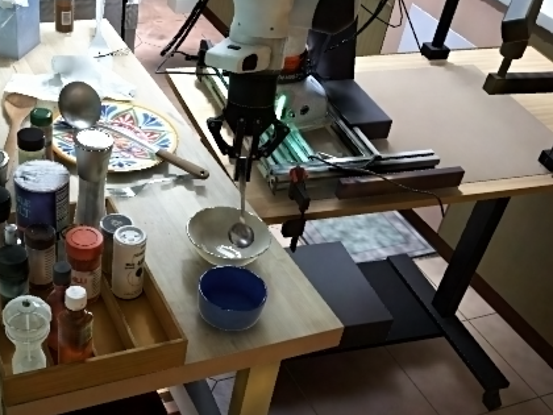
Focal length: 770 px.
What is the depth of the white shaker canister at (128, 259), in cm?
122.2
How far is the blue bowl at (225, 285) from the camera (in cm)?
121.6
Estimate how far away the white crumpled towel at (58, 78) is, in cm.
170.0
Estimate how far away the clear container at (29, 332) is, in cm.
100.8
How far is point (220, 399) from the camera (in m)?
2.29
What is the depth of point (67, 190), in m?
1.19
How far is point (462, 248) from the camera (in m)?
2.35
